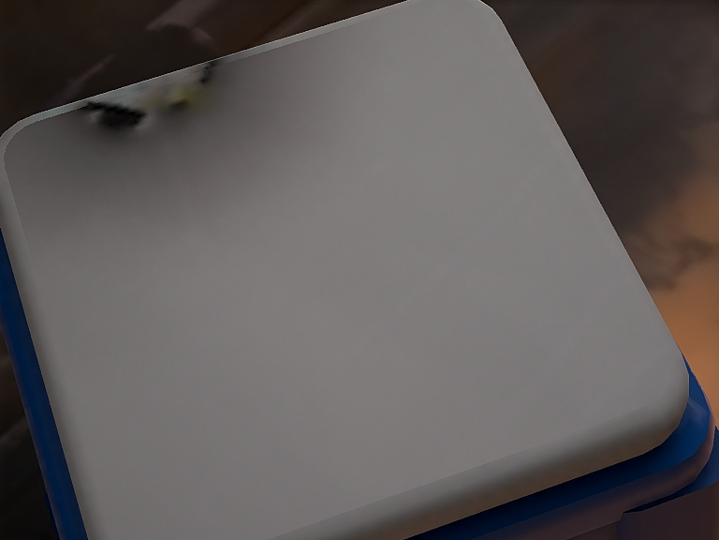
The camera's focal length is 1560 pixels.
Point (558, 241) appears at a camera distance of 26.7 in.
The camera is separated from point (307, 350) by 25.8 in.
From the viewpoint of this photo, the stool seat cushion at pixel (297, 217) is 27.2 in away.
Measured point to point, the stool seat cushion at pixel (297, 217) and point (307, 350) are 2.6 in apart.
The camera sees point (68, 273) at a depth of 26.9 in.
The distance between the camera and point (374, 502) comes out to 24.3 in.
Point (300, 249) sits 26.9 in from the camera.
